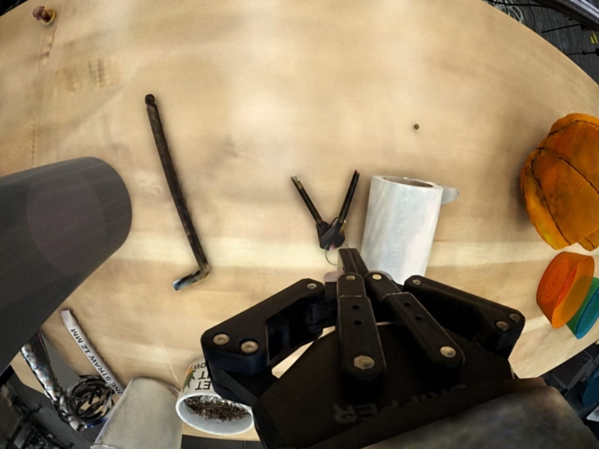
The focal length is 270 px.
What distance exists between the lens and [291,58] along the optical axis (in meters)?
0.18

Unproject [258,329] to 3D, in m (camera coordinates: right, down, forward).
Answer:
(-0.013, 0.034, 0.085)

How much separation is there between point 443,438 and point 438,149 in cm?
23.3

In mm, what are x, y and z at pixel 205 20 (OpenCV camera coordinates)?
(-73, -160, 164)

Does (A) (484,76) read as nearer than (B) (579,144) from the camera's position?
No

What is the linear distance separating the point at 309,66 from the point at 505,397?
21.6 cm

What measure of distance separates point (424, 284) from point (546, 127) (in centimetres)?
29.0

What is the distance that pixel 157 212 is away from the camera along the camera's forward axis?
0.21 meters

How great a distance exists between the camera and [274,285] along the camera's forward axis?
9.31 inches

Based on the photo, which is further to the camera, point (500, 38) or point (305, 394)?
point (500, 38)

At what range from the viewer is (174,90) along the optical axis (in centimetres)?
17.9

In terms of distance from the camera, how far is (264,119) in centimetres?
19.4

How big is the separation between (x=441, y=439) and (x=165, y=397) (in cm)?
32.4

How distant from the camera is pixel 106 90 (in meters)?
0.17

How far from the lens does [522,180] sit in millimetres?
213

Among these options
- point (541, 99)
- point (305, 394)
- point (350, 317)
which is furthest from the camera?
point (541, 99)

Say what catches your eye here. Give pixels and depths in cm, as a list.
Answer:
- blue bowl (591, 306): 29.9 cm
- orange bowl (564, 282): 23.1 cm
- thin black stick (166, 163): 18.8 cm

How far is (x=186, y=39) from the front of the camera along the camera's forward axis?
0.548 feet
